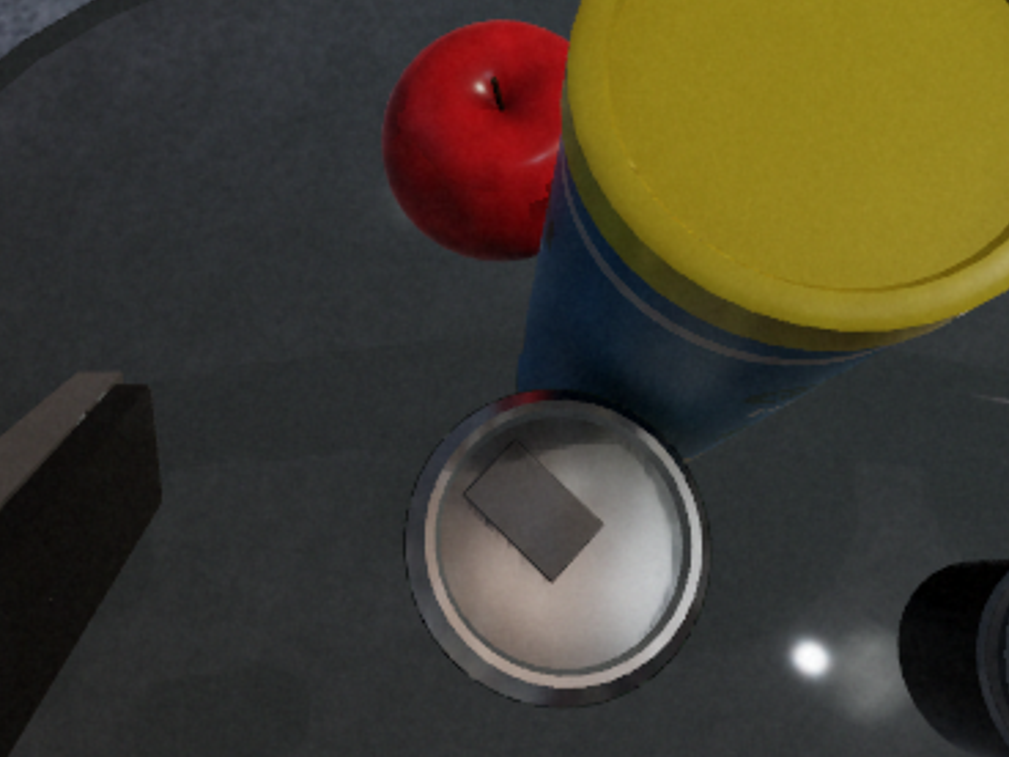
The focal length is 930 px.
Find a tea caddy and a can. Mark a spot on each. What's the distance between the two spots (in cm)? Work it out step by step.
Tea caddy: pixel (884, 86), depth ~ 12.1 cm
Can: pixel (582, 607), depth ~ 16.2 cm
Gap across the image ~ 9.0 cm
Depth gap = 16.2 - 12.1 = 4.1 cm
Distance = sqrt(gap across the image**2 + depth gap**2) = sqrt(9.0**2 + 4.1**2) = 9.9 cm
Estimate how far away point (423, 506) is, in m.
0.171
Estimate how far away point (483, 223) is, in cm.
26.8
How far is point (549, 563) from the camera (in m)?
0.163
